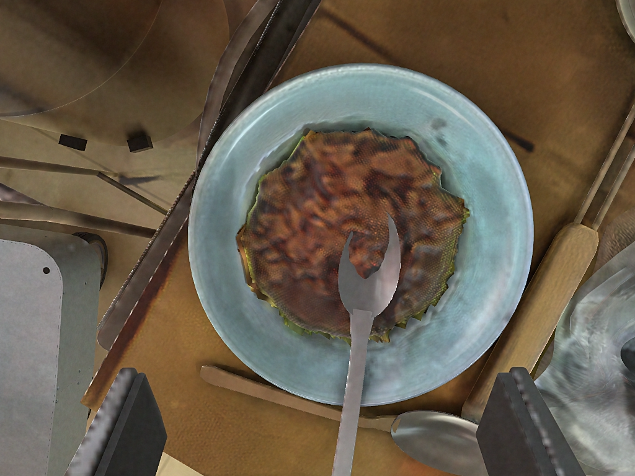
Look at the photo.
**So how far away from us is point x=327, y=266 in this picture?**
24.8 cm.

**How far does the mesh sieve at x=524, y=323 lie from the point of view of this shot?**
26.8 cm.

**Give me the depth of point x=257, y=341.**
23.2 cm.

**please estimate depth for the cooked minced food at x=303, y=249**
24.6 cm.

